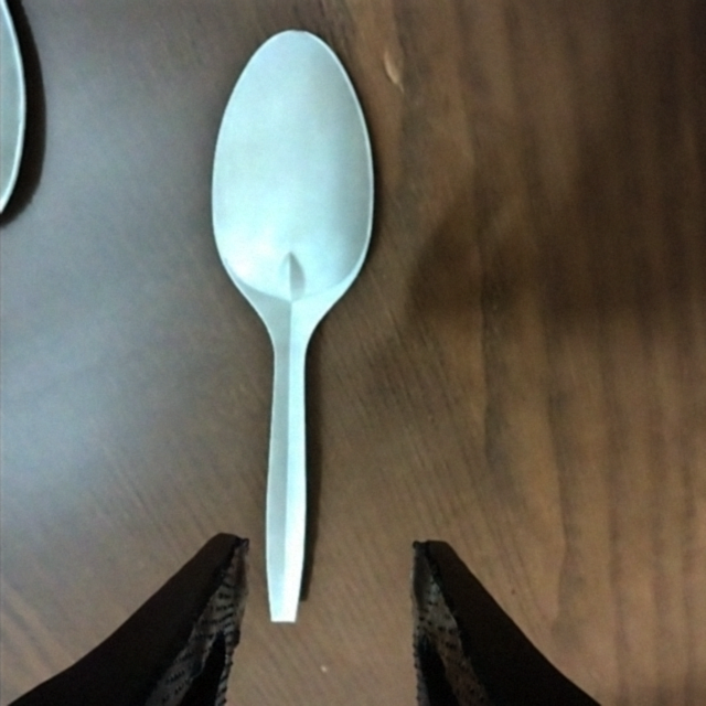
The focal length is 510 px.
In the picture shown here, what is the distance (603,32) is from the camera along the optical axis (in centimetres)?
11.1

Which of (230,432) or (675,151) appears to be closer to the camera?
(675,151)

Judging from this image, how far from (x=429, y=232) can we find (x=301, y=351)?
4.4 cm

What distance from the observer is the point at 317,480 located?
0.507 ft

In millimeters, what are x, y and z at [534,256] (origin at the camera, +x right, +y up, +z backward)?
(46, 25, -130)

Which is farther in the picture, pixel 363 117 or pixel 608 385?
pixel 608 385

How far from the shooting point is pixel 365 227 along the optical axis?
119 millimetres

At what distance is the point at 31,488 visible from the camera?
152 mm

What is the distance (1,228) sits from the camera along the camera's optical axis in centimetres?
12.2

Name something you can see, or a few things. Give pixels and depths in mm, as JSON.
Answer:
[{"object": "white spoon", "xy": [277, 145], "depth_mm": 106}]

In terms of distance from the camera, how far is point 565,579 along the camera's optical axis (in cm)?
17.5

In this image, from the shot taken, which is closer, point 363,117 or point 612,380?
point 363,117

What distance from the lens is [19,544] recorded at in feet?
0.524

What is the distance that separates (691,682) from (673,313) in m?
0.159

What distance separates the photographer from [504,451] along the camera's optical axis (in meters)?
0.153

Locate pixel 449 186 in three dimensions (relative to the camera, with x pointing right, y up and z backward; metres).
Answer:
(0.023, 0.040, -0.122)

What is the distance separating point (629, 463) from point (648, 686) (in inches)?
4.33

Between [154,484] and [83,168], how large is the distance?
8.9 cm
